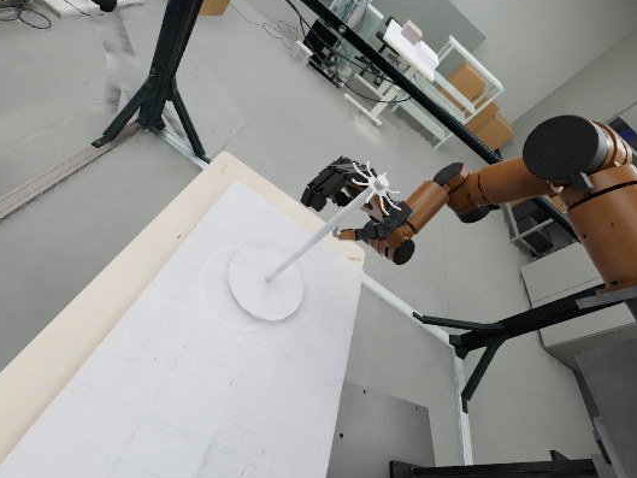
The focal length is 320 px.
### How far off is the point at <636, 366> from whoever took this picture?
49.1 centimetres.

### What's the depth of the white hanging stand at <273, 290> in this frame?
80.9 centimetres.

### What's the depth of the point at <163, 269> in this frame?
68.7 centimetres.

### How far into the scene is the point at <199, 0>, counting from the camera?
119.7 centimetres.

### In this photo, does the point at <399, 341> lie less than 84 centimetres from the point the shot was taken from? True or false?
False.

